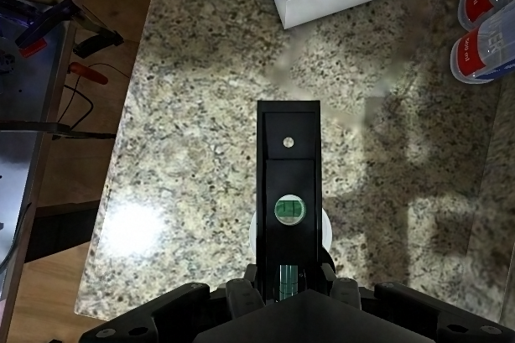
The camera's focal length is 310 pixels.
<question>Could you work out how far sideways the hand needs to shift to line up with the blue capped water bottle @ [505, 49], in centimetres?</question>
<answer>right by 22.3 centimetres</answer>
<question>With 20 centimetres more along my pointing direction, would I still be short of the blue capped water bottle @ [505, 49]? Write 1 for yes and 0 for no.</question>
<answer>0</answer>
